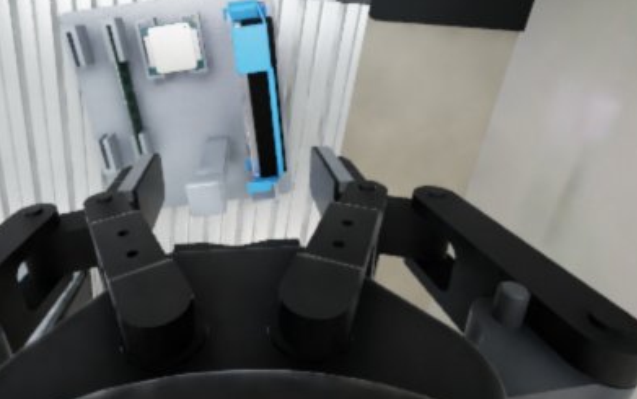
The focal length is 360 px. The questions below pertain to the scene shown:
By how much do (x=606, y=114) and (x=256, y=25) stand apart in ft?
3.454

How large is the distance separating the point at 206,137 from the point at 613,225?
3.219 ft

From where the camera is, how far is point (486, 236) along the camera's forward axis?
3.83 inches

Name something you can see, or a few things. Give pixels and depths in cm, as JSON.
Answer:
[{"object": "blue drive caddy", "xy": [258, 70], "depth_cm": 20.9}, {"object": "processor chip", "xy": [175, 51], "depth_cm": 31.1}, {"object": "green ram stick", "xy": [129, 93], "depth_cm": 32.0}]

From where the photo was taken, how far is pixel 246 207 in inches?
16.94

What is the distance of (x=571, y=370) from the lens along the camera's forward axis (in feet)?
0.250

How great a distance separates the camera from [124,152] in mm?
363

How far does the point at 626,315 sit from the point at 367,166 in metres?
1.297

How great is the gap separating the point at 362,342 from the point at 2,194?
19.06 inches

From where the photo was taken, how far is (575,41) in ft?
3.472

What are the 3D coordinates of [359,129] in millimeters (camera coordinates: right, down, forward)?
(120, -251, 1289)

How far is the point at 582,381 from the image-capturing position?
7.4 cm

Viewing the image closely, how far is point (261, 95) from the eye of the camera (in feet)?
0.717

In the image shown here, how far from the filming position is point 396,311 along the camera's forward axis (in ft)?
0.243

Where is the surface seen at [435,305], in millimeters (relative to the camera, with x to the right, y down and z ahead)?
(439, 411, 1683)

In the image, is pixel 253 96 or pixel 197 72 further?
pixel 197 72

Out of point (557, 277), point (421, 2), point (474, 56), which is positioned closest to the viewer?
point (557, 277)

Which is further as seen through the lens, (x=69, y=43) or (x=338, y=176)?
(x=69, y=43)
